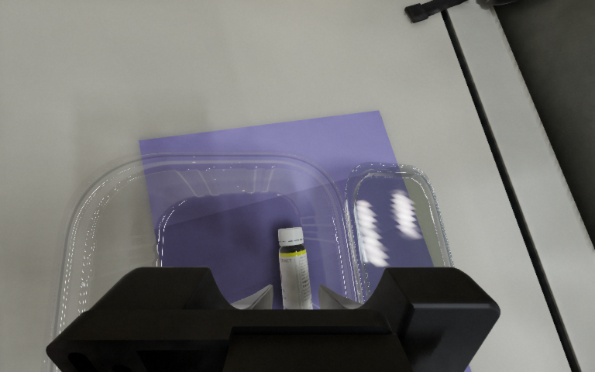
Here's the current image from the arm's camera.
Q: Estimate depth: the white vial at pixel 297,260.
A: 15.2 cm.
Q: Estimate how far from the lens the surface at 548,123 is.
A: 35.0 cm.
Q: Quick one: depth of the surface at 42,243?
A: 13.4 cm.
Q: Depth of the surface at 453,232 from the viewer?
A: 24.0 cm.
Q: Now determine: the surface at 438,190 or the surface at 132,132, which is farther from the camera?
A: The surface at 438,190.
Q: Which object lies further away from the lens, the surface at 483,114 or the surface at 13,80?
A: The surface at 483,114.
